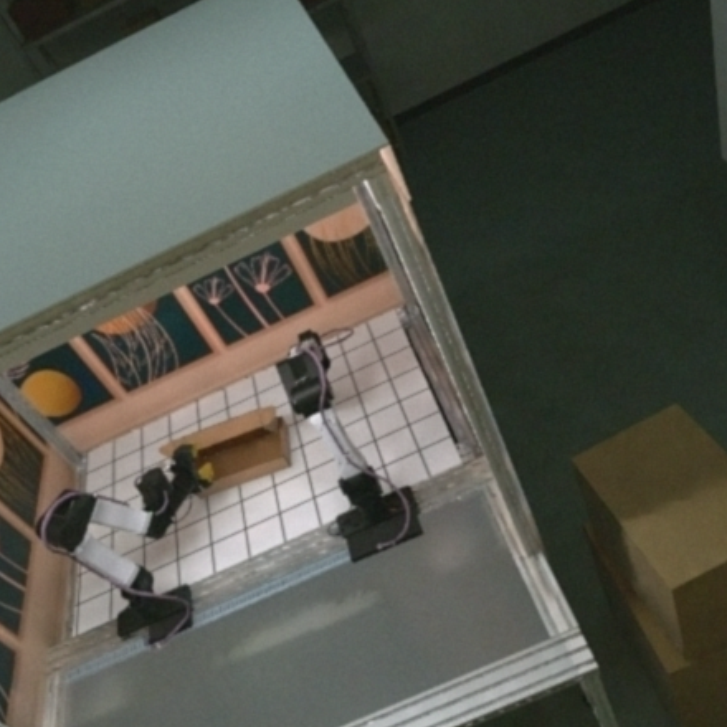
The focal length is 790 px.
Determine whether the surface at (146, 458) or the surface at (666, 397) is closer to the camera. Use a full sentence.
In the comparison between the surface at (146, 458) and the surface at (666, 397), the closer to the camera is the surface at (146, 458).
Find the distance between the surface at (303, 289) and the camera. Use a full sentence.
The distance from the camera to the surface at (303, 289) is 241 cm.
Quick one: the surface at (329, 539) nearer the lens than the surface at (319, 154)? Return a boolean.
false
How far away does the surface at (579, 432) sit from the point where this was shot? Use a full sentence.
The surface at (579, 432) appears at a camera distance of 286 cm.
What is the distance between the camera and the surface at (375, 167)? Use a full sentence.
Looking through the camera, the surface at (375, 167) is about 106 cm away.
